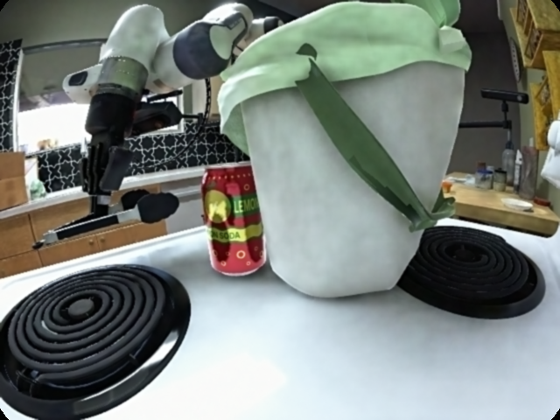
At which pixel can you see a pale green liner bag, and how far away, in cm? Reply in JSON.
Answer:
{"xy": [351, 41], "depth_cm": 11.3}

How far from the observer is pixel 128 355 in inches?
4.85

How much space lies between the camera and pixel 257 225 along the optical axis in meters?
0.25

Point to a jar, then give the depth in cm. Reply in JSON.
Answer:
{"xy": [498, 186], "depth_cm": 67.0}

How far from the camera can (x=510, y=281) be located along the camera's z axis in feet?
0.52

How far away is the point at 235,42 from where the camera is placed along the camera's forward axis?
344 millimetres

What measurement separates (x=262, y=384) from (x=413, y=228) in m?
0.14

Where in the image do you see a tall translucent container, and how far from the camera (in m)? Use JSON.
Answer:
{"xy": [526, 185], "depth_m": 0.515}

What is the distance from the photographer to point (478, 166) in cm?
95.5

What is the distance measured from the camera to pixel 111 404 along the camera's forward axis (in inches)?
3.25

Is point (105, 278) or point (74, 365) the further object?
point (105, 278)

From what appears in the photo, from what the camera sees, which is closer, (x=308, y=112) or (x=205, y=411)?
(x=205, y=411)

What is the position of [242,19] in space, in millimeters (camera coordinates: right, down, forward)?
(-79, -405, 386)

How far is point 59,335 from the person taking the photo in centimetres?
11.7

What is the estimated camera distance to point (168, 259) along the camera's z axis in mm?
297

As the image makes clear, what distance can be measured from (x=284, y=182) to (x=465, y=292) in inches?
8.01

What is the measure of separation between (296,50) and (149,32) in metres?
0.29

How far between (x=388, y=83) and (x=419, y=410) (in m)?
0.20

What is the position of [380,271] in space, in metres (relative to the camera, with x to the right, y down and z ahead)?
(0.090, 0.055, 0.195)

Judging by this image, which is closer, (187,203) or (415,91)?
(415,91)
